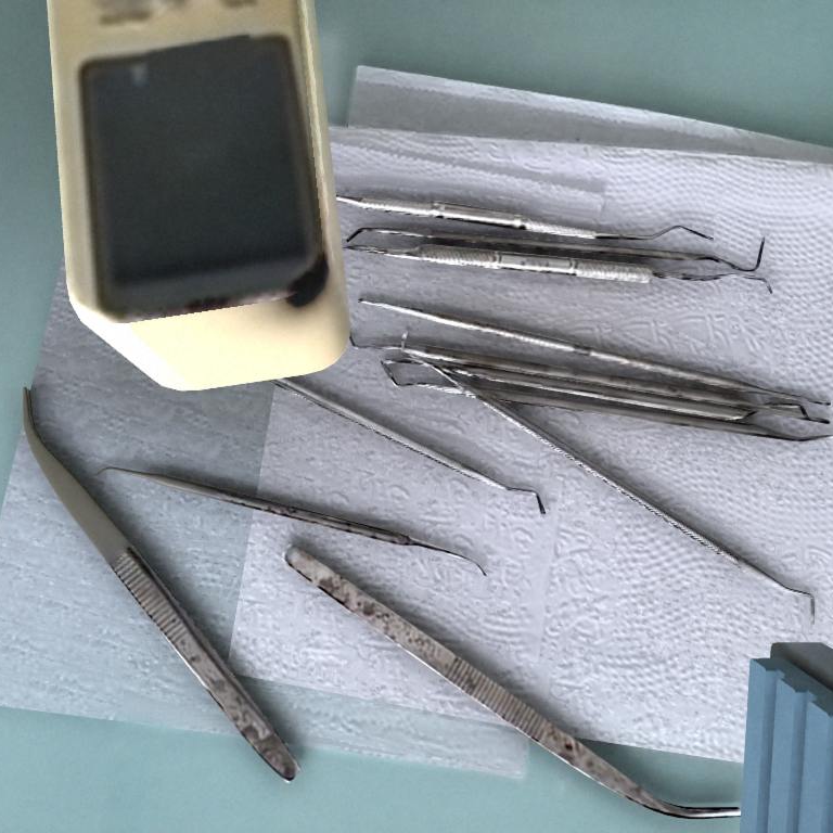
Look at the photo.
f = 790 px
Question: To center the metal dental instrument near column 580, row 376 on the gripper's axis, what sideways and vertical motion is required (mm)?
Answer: That's 100 millimetres right and 26 millimetres up.

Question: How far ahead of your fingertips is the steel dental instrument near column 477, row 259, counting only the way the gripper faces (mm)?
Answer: 207 millimetres forward.

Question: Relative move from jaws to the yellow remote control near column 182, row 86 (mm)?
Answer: It's 20 millimetres left, 84 millimetres up and 58 millimetres forward.

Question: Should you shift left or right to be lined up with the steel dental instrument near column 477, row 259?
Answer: My answer: right.

